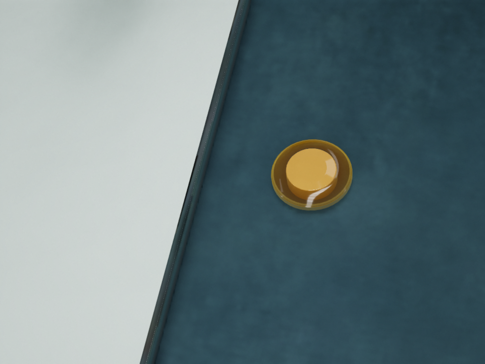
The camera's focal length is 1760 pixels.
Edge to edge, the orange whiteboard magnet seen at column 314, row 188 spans three centimetres.
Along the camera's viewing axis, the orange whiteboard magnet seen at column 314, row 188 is sixty-five centimetres out.
